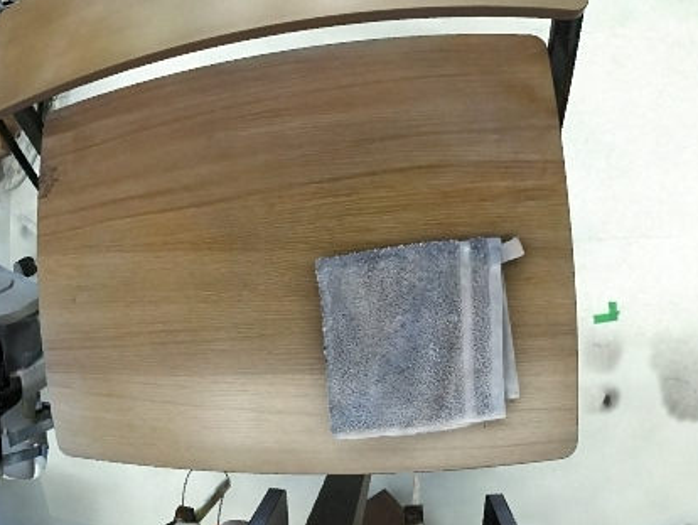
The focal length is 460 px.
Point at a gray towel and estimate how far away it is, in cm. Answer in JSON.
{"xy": [444, 313], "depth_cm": 40.6}
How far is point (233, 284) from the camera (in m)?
0.441
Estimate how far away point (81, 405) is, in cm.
45.3
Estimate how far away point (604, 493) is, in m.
1.141
